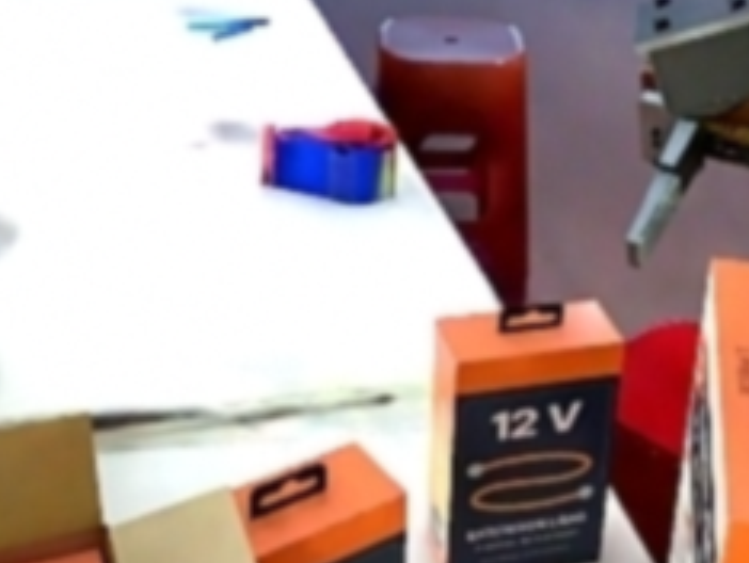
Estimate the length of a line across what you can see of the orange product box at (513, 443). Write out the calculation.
True span ≈ 11.7 cm
Edge pixels: (432, 440), (611, 448)
Span in the image = √((611 - 432)² + (448 - 440)²) = 179 px
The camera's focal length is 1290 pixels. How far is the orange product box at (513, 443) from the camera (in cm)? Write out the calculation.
Depth = focal length × true span / span in the image = 1290 × 11.7 / 179 = 84.3 cm
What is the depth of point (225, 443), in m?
0.977
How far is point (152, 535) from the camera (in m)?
0.596
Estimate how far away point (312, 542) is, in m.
0.635
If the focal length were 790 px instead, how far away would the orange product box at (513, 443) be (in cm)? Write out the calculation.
Depth = focal length × true span / span in the image = 790 × 11.7 / 179 = 51.6 cm
